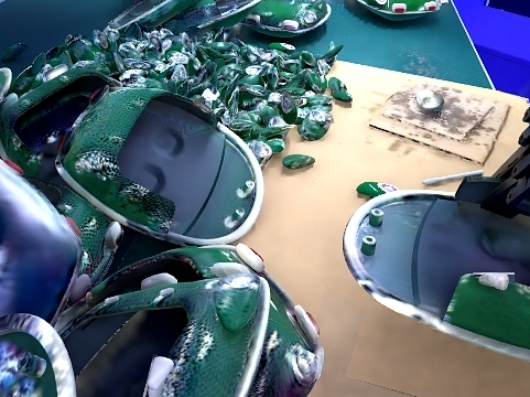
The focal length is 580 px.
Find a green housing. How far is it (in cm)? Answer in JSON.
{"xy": [134, 149], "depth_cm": 51.1}
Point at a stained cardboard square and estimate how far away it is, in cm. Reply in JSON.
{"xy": [472, 147], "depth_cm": 63.6}
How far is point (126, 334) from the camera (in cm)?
34.8
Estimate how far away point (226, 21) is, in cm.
83.1
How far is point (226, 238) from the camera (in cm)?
48.7
